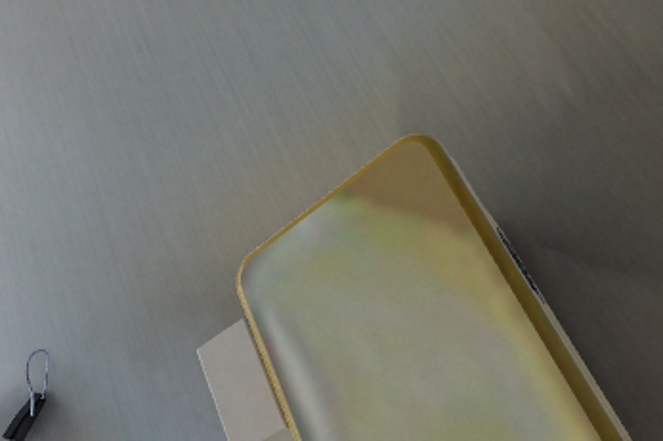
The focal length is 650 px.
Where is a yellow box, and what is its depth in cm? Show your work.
Position in the image: (388, 401)
Endpoints: (292, 435), (546, 308)
Apparent size = sqrt((546 - 292)^2 + (435 - 308)^2) = 284 px
Real size: about 14.6 cm
Depth = focal length * real size / apparent size = 650 * 14.6 / 284 = 33.4 cm
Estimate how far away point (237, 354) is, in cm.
47.7
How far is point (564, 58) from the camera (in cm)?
48.5
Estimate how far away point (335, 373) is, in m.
0.35
